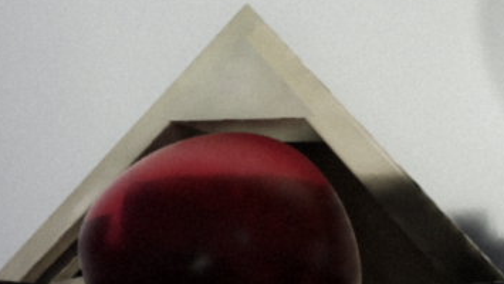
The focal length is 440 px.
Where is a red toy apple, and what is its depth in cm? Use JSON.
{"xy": [250, 237], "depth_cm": 9.3}
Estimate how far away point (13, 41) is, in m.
0.243
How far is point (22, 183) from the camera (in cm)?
23.2
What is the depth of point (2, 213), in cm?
23.8
